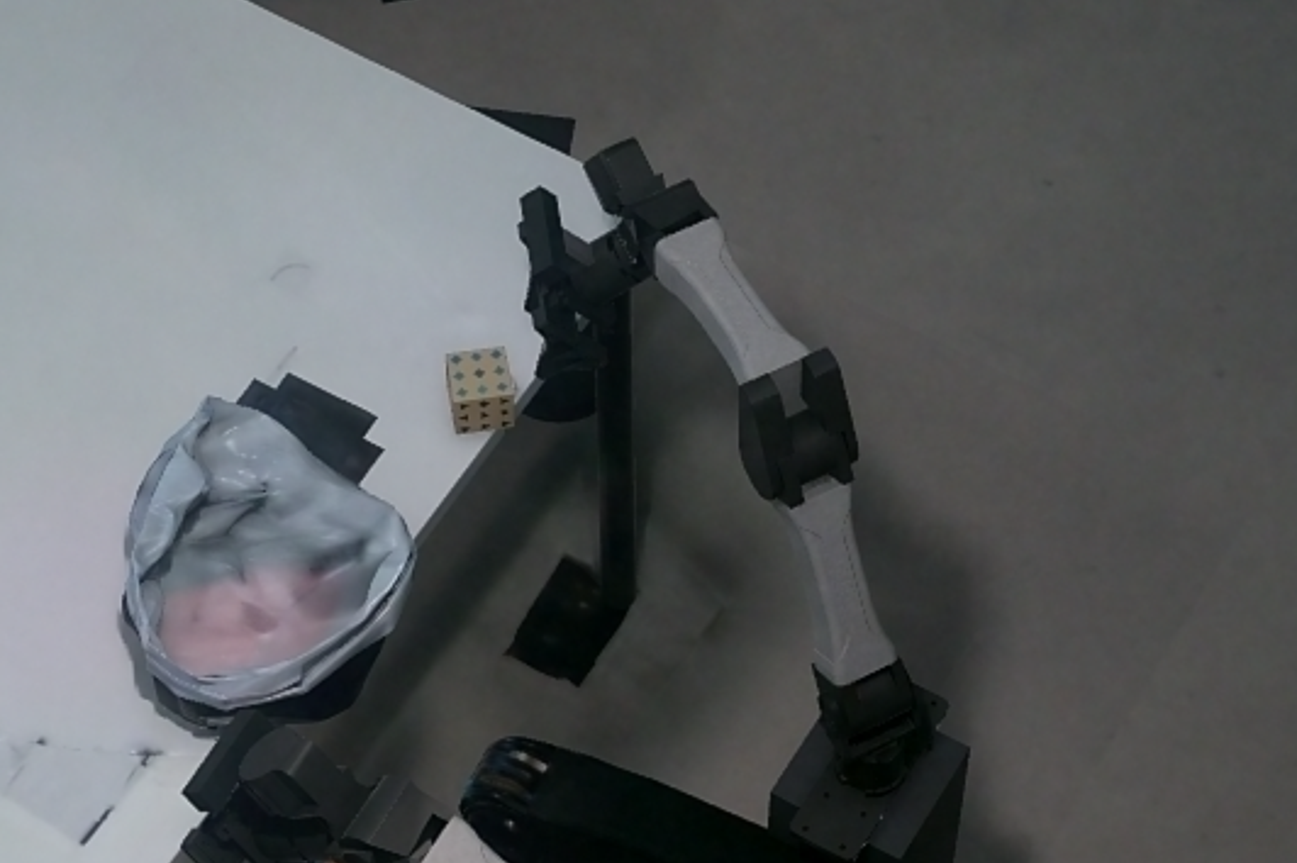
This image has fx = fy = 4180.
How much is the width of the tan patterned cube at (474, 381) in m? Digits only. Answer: 0.06
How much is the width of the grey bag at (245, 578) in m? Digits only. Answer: 0.26
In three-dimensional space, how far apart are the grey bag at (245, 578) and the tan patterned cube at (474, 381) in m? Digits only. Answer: 0.29
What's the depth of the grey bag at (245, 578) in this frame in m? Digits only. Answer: 3.94
